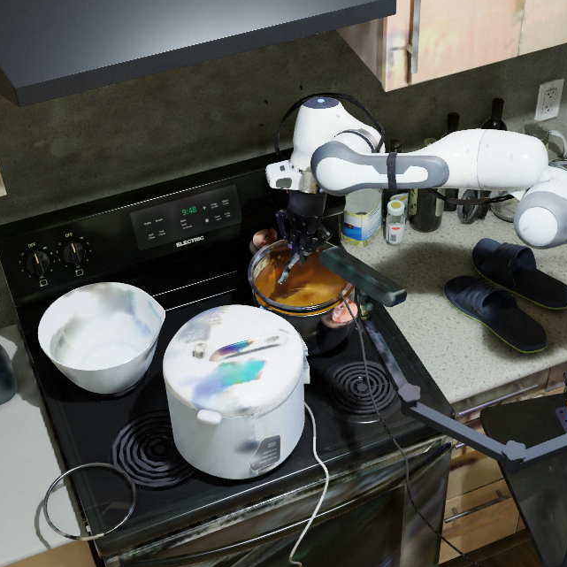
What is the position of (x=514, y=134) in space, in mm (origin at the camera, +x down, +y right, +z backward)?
(-265, 411, -1894)

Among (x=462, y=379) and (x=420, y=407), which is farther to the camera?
(x=462, y=379)

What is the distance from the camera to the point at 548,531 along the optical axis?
6.609 ft

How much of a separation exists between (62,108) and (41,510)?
79.9cm

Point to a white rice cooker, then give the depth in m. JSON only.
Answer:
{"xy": [222, 397], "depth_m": 1.899}

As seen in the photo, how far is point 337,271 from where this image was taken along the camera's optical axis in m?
1.852

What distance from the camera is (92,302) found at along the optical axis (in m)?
2.297

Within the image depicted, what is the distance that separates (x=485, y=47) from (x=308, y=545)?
1.088 meters

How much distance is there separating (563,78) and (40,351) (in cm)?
142.1

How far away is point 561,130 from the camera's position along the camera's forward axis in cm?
277.0

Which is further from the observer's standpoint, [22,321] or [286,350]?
[22,321]

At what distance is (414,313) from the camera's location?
2441 millimetres

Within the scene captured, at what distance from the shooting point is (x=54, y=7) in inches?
64.48

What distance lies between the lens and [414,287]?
2501mm

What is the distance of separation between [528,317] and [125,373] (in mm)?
911

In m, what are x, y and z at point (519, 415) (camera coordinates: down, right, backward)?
(0.279, 0.500, -2.221)

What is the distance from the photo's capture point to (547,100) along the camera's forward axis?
2.661m

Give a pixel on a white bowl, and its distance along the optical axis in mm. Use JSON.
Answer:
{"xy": [98, 324], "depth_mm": 2321}

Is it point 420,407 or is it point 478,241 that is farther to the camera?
point 478,241
